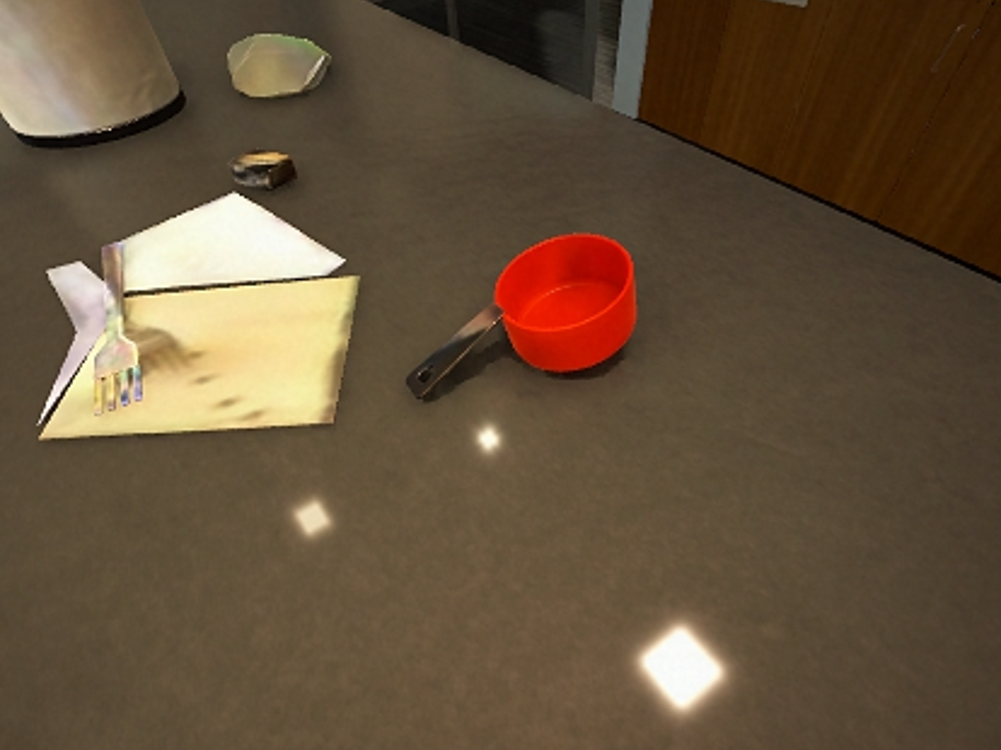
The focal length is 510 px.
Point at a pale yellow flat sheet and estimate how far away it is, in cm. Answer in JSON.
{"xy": [177, 339], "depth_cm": 31.0}
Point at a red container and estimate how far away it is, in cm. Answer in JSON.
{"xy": [579, 306], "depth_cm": 29.4}
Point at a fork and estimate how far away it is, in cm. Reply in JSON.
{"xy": [126, 361], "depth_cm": 29.4}
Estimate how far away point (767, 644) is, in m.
0.19
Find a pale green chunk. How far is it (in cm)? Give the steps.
Location: (279, 68)
Edge pixels: (227, 66), (325, 66)
Span in pixels = 325 − 227 = 98 px
True span ≈ 11.4 cm
Distance = focal length × true span / span in pixels = 510 × 11.4 / 98 = 59.3 cm
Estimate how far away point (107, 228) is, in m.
0.41
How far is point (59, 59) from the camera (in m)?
0.46
